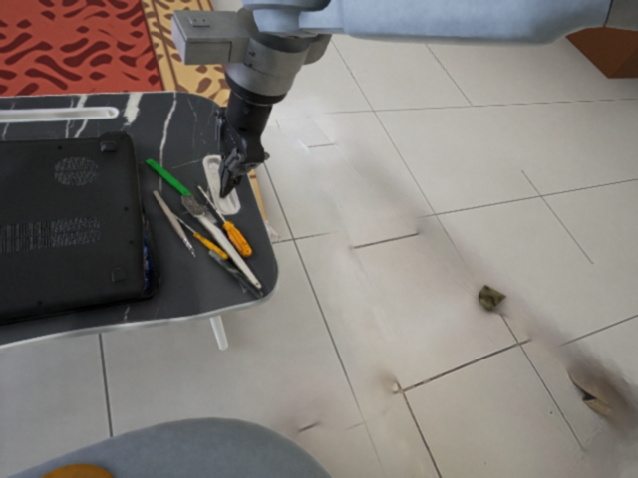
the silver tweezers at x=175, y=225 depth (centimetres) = 54.1
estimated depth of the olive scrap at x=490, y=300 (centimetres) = 94.9
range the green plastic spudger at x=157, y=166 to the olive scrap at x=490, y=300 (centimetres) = 76.1
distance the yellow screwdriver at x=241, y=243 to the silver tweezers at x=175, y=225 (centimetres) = 8.8
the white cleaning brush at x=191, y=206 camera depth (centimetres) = 55.6
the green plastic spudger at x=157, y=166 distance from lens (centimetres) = 59.2
